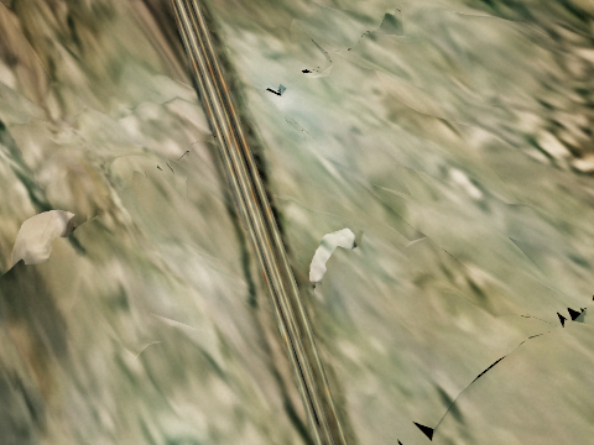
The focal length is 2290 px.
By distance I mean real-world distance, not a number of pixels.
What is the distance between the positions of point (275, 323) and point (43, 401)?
0.262 m

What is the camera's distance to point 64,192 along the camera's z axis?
2.577 meters

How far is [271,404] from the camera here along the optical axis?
2.420 metres

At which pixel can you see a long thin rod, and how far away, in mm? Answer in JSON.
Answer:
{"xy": [288, 270], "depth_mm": 2496}

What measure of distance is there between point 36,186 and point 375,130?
0.395m

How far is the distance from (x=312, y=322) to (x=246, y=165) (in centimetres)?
23.2

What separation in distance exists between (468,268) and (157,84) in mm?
446

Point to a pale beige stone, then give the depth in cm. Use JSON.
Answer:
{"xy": [29, 237], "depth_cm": 250.2}

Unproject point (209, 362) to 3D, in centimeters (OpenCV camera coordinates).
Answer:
(-9.3, 15.0, 243.9)

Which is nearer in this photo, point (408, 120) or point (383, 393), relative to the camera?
point (383, 393)

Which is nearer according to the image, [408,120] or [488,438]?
[488,438]

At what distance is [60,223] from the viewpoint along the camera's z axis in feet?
8.264

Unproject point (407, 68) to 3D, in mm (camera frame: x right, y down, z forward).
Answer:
(131, -183, 2713)

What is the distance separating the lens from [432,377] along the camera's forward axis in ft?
7.972

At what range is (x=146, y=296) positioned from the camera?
8.150 feet

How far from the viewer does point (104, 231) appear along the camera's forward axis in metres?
2.519

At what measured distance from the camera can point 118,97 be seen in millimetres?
2677

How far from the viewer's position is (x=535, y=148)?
264.8 cm

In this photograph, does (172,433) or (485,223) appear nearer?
(172,433)
